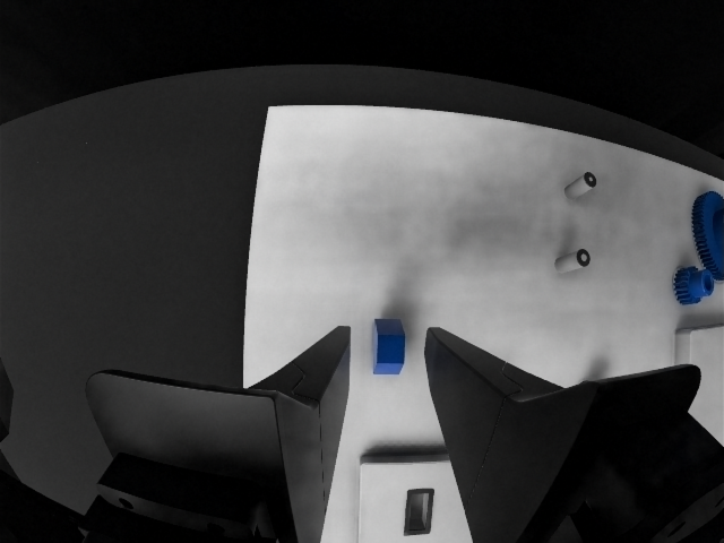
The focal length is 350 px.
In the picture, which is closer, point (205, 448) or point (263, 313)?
point (205, 448)

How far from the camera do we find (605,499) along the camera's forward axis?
31 mm

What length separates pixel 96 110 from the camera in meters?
0.163

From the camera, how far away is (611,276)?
146 millimetres

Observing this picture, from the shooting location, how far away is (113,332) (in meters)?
0.143

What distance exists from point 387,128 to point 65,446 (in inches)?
9.90

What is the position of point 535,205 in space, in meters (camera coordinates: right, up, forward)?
(0.083, 0.032, 0.150)

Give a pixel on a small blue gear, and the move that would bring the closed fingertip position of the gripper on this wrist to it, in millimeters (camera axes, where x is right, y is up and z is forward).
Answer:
[686,287], offset (175, 14, 25)

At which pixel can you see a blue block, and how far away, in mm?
(386, 355), 113 mm

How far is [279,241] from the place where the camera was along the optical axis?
5.69 inches

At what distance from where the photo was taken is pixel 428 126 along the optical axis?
0.155 metres

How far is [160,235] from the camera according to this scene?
0.494 ft

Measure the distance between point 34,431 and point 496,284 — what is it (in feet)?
0.916

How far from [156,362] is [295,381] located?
11.7 centimetres

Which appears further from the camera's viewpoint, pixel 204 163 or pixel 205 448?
pixel 204 163

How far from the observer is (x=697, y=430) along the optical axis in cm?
3.2

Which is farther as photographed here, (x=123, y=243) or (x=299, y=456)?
(x=123, y=243)

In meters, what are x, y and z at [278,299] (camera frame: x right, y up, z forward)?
(-0.034, -0.011, 0.141)

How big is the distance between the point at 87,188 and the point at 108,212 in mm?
27
